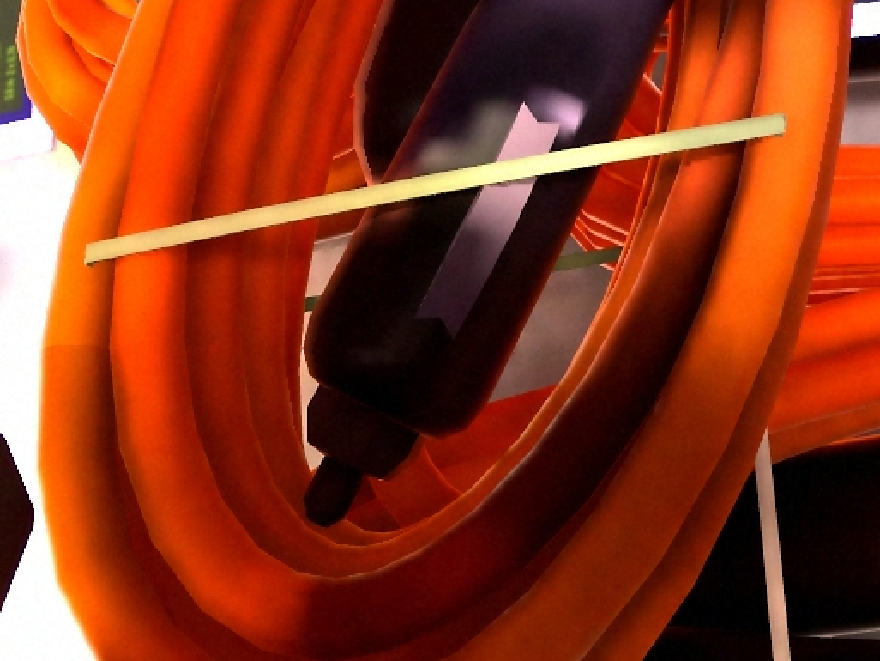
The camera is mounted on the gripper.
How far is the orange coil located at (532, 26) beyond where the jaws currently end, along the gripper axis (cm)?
Close to 4.3cm.

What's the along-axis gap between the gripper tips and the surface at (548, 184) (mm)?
About 32mm along the axis.

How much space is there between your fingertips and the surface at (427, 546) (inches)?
Around 0.8in to the surface at (427, 546).

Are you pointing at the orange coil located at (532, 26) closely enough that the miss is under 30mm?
yes

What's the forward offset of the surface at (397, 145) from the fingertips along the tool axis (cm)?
4.6cm.

